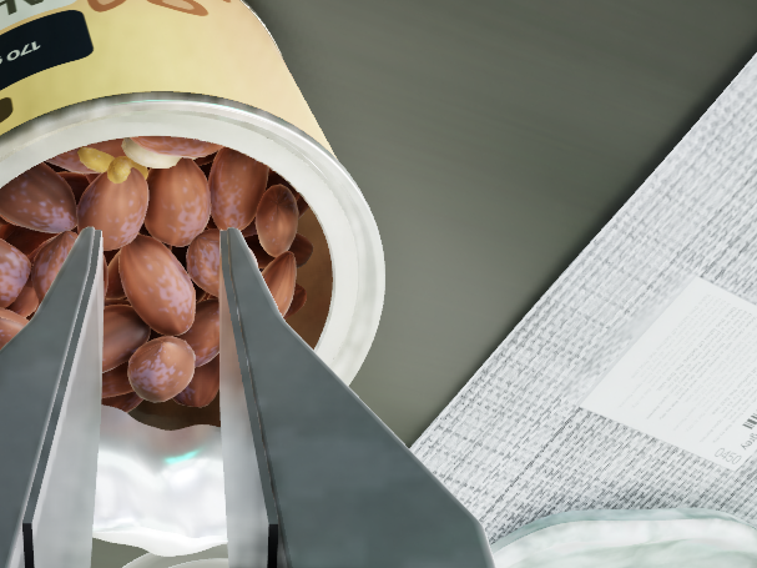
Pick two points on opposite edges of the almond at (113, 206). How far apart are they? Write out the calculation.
True size: about 1.2 cm
Edge pixels: (84, 192), (143, 221)
Size in pixels = sqrt((143 - 84)^2 + (221 - 192)^2) = 66 px
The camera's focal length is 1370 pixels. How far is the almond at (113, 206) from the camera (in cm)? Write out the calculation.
Distance from the camera = focal length * true size / size in pixels = 1370 * 1.2 / 66 = 24.9 cm
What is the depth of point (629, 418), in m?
0.360
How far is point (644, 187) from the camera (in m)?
0.315
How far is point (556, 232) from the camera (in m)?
0.321
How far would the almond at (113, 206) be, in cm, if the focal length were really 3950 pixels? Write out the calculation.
Distance from the camera = focal length * true size / size in pixels = 3950 * 1.2 / 66 = 71.8 cm
